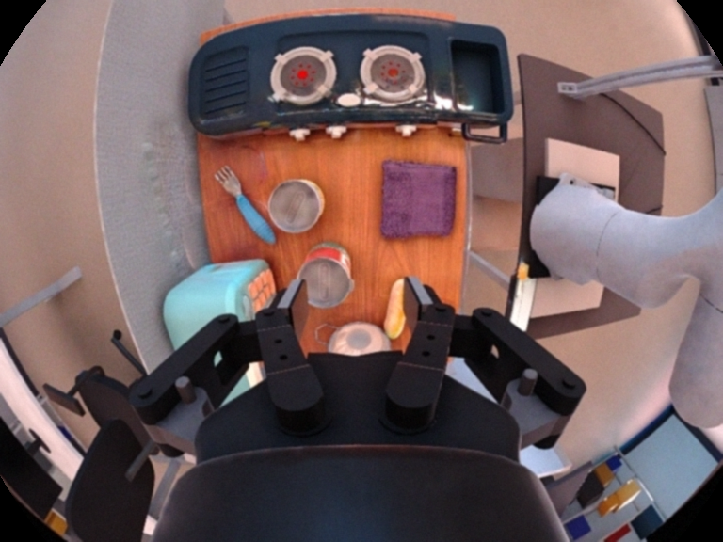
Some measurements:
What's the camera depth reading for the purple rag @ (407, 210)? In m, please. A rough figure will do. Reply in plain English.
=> From where the picture was taken, the purple rag @ (407, 210) is about 0.38 m away.
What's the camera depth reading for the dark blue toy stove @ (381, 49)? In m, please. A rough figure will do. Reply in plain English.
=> From where the picture was taken, the dark blue toy stove @ (381, 49) is about 0.28 m away.
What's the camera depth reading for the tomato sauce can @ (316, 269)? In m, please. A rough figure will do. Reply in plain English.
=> From where the picture was taken, the tomato sauce can @ (316, 269) is about 0.34 m away.
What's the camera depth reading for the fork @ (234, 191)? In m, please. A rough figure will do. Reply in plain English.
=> From where the picture was taken, the fork @ (234, 191) is about 0.37 m away.
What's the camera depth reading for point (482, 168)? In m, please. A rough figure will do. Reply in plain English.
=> From where the picture was taken, point (482, 168) is about 0.80 m away.
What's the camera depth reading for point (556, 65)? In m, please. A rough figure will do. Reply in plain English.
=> From where the picture was taken, point (556, 65) is about 0.32 m away.
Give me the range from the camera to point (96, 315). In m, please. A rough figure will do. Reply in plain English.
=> The camera is separated from point (96, 315) by 1.21 m.
